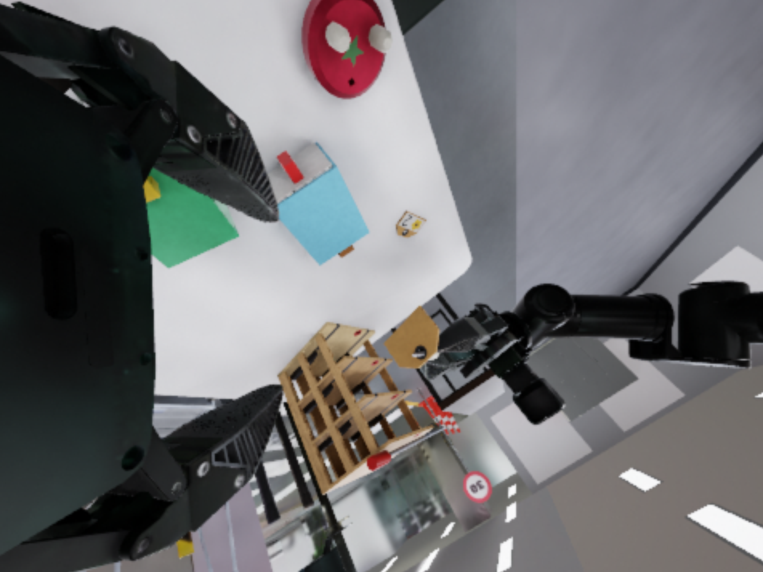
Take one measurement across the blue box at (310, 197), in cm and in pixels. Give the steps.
Real span ≈ 14.0 cm
Endpoints: (288, 152), (340, 257)
Apparent span = √((340 − 288)² + (257 − 152)²) = 117 px
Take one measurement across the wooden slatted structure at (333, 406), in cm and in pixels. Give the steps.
Real span ≈ 21.9 cm
Endpoints: (298, 428), (387, 373)
Apparent span = √((387 − 298)² + (428 − 373)²) = 105 px
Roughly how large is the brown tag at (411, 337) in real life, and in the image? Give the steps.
Real span ≈ 4.3 cm
Endpoints: (399, 325), (431, 357)
Apparent span = √((431 − 399)² + (357 − 325)²) = 45 px
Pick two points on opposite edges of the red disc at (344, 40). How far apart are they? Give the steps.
Real span ≈ 5.6 cm
Endpoints: (301, 40), (368, 40)
Apparent span = 368 − 301 = 67 px
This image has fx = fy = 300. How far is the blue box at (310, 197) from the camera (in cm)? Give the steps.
Depth = focal length × real span / apparent span = 300 × 14.0 / 117 = 35.9 cm
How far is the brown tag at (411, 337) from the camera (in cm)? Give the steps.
Depth = focal length × real span / apparent span = 300 × 4.3 / 45 = 28.7 cm
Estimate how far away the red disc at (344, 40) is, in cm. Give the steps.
Depth = focal length × real span / apparent span = 300 × 5.6 / 67 = 25.1 cm
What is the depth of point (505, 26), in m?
1.109
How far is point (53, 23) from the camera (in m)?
0.066
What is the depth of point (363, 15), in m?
0.239
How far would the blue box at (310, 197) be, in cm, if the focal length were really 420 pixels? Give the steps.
Depth = focal length × real span / apparent span = 420 × 14.0 / 117 = 50.3 cm
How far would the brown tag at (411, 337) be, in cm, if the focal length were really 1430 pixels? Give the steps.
Depth = focal length × real span / apparent span = 1430 × 4.3 / 45 = 136.6 cm
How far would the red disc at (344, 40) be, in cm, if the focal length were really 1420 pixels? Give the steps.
Depth = focal length × real span / apparent span = 1420 × 5.6 / 67 = 118.7 cm
